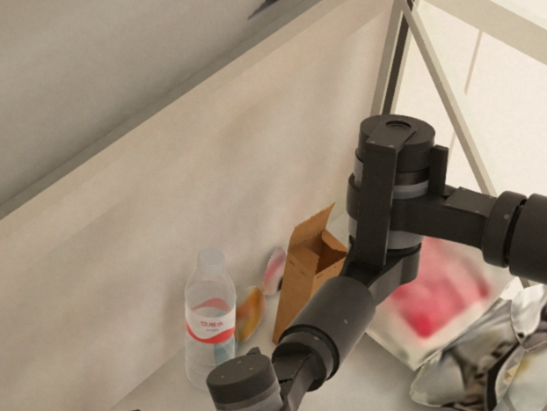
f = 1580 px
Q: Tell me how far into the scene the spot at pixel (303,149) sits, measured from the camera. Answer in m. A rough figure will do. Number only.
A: 1.9
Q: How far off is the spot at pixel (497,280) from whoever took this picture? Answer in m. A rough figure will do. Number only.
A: 2.0
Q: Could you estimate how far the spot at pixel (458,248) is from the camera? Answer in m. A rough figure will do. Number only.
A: 2.0
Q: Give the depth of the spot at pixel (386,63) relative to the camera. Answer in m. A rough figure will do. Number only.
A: 2.0
